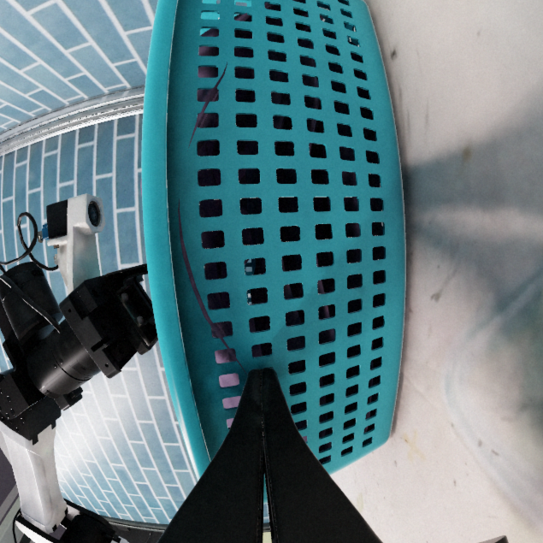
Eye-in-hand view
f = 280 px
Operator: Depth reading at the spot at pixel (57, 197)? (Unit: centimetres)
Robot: 38.2 cm
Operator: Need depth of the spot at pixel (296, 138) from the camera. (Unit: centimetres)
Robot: 9.5 cm
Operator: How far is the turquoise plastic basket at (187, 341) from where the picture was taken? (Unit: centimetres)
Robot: 9.2 cm
